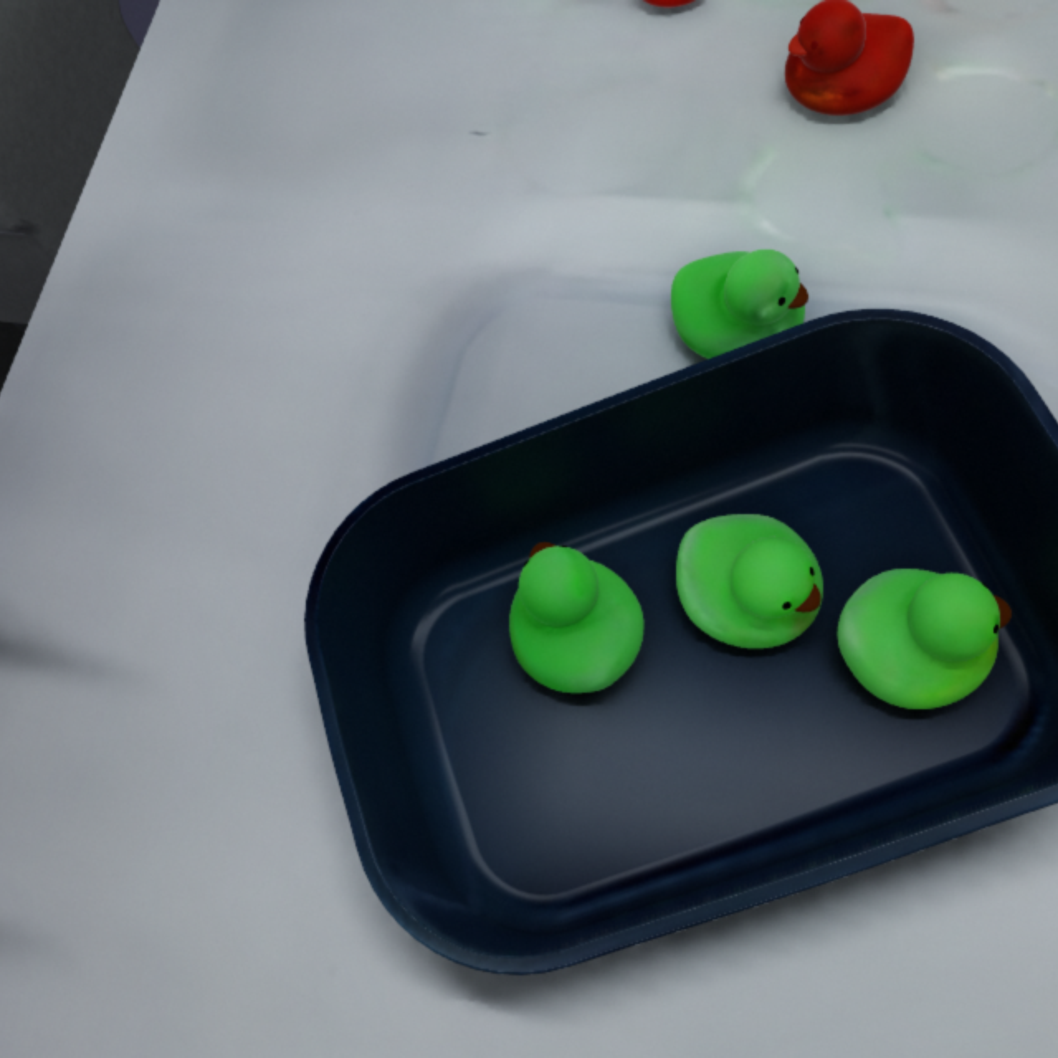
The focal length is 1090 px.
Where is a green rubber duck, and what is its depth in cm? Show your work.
Position in the image: (589, 619)
Edges: (515, 595), (636, 655)
Span in the image = √((636 − 515)² + (655 − 595)²) = 135 px
True span ≈ 4.9 cm
Depth = focal length × true span / span in the image = 1090 × 4.9 / 135 = 39.6 cm
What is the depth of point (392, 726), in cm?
39.4
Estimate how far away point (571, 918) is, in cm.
36.9
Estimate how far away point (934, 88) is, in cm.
46.6
